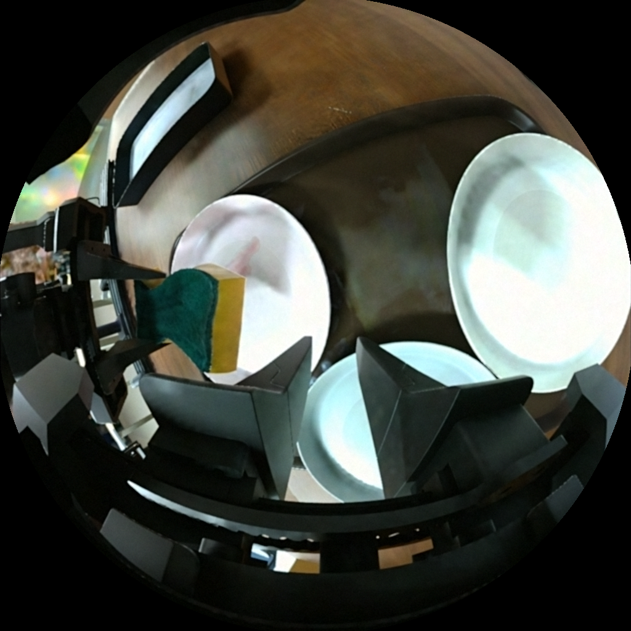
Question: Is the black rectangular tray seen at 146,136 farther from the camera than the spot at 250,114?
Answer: Yes.

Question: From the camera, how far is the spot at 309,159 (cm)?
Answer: 14 centimeters.

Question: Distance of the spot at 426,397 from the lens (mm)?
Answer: 44 millimeters.

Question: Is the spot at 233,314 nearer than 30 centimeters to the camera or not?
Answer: Yes.

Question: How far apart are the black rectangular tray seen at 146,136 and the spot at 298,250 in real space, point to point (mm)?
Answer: 389 millimeters.

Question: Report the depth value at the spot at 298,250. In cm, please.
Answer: 17 centimeters.

